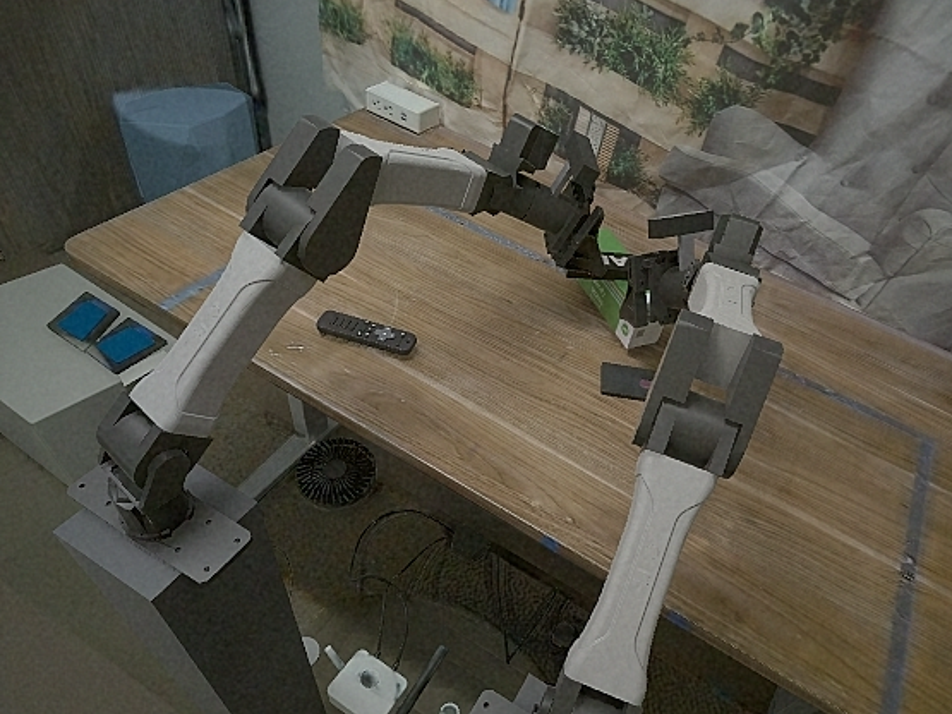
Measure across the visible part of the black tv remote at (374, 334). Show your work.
True size ~ 14.3 cm
Edges: (318, 319), (414, 346)
Size in pixels = sqrt((414 - 318)**2 + (346 - 319)**2) = 100 px
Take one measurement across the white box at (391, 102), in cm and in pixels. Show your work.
True size ~ 15.8 cm
Edges: (365, 91), (437, 123)
Size in pixels = sqrt((437 - 365)**2 + (123 - 91)**2) = 79 px
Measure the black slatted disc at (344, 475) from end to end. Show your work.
True size ~ 21.6 cm
Edges: (295, 475), (376, 475)
Size in pixels = 376 - 295 = 81 px
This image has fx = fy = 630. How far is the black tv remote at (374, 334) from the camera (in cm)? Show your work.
Depth = focal length * true size / size in pixels = 630 * 14.3 / 100 = 90.1 cm
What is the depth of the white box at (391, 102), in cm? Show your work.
Depth = focal length * true size / size in pixels = 630 * 15.8 / 79 = 126.0 cm
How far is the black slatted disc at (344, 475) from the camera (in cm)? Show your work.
Depth = focal length * true size / size in pixels = 630 * 21.6 / 81 = 168.0 cm
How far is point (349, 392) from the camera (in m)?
0.846
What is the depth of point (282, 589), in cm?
88.0
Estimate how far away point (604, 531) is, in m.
0.771
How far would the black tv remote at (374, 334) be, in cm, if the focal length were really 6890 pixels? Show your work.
Depth = focal length * true size / size in pixels = 6890 * 14.3 / 100 = 985.3 cm
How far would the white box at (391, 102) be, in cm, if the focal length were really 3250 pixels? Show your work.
Depth = focal length * true size / size in pixels = 3250 * 15.8 / 79 = 650.0 cm
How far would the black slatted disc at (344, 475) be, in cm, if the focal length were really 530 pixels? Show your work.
Depth = focal length * true size / size in pixels = 530 * 21.6 / 81 = 141.3 cm
